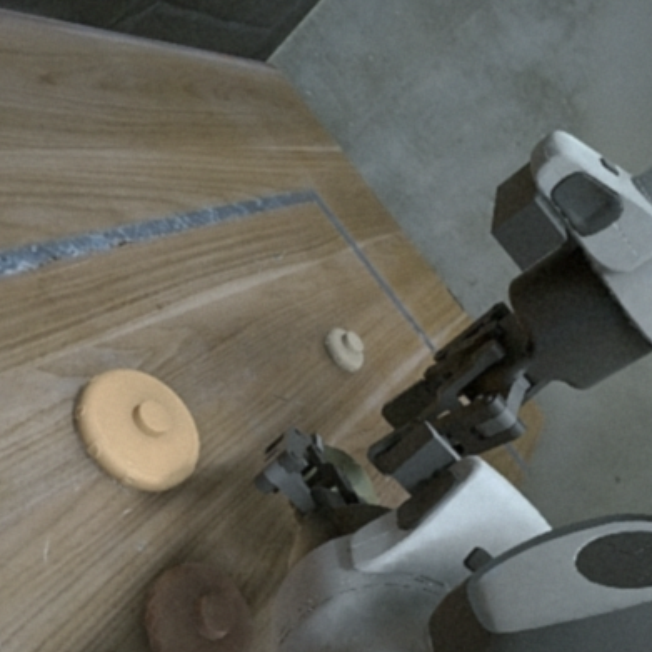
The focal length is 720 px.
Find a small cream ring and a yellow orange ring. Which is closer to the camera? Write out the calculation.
Small cream ring: pixel (347, 352), depth ≈ 76.2 cm
Yellow orange ring: pixel (137, 404), depth ≈ 49.4 cm
Depths: 49.4 < 76.2
Answer: yellow orange ring
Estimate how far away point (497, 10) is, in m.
1.06
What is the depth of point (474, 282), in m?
1.18
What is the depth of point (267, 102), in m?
1.06
